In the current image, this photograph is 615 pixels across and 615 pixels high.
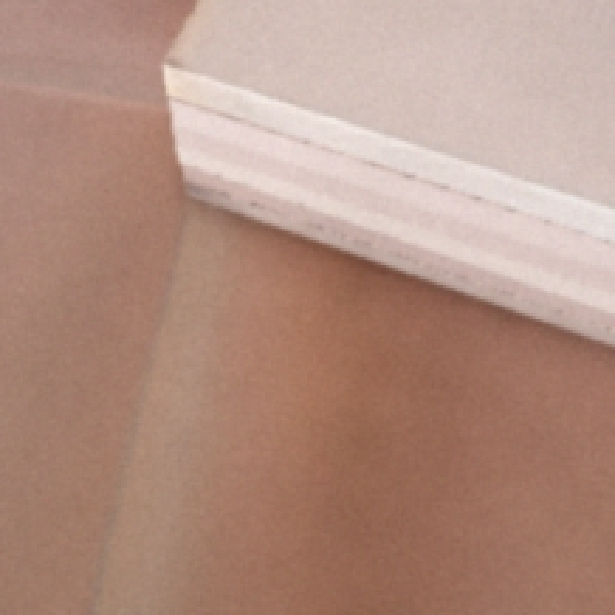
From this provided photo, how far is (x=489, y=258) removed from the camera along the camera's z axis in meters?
0.173

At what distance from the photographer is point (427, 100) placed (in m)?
0.121

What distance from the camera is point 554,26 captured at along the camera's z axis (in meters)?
0.133

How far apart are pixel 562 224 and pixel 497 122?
0.035 meters

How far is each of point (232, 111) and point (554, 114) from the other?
0.301ft

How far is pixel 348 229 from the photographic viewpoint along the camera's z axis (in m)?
0.185

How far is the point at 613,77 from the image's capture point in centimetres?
13.3

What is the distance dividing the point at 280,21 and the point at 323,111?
3.5cm

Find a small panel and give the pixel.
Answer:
[404, 215]

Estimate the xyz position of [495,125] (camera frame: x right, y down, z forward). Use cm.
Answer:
(5.1, -5.6, 12.4)

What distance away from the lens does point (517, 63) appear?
12.9cm

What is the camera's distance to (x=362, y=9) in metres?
0.123

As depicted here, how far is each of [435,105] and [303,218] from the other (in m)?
0.078

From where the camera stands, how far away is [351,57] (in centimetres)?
12.0

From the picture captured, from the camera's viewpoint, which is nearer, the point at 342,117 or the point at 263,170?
the point at 342,117

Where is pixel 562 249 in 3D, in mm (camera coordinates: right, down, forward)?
(76, -26, 152)
